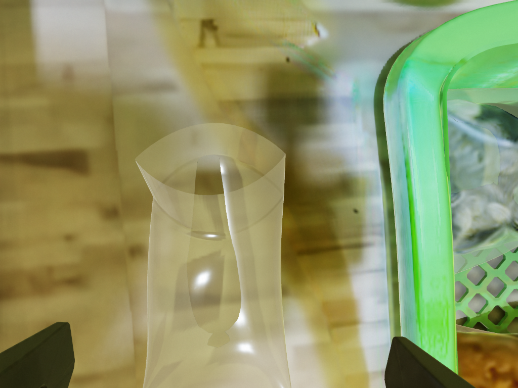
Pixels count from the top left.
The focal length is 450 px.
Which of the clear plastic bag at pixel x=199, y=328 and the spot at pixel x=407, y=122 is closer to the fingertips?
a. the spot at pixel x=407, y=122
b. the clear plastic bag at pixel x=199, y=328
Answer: b. the clear plastic bag at pixel x=199, y=328
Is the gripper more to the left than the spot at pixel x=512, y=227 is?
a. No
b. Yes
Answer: b. Yes
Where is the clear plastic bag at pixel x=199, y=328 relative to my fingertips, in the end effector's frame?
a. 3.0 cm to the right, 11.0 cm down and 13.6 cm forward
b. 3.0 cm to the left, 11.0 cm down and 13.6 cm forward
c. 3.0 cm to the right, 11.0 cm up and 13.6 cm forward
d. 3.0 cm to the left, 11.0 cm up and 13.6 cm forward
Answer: b. 3.0 cm to the left, 11.0 cm down and 13.6 cm forward
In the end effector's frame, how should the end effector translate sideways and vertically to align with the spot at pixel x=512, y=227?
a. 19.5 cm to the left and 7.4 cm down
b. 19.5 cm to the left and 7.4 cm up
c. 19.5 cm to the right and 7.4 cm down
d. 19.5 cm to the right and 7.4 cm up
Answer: c. 19.5 cm to the right and 7.4 cm down
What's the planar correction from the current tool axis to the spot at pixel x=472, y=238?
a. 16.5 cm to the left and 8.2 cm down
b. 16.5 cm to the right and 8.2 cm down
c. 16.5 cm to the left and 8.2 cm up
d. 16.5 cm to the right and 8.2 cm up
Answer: b. 16.5 cm to the right and 8.2 cm down
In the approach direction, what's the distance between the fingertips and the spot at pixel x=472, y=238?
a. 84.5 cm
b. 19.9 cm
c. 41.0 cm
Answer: b. 19.9 cm
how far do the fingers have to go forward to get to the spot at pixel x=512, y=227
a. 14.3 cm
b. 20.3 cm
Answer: b. 20.3 cm
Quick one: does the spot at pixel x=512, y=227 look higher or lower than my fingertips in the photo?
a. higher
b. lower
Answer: a. higher
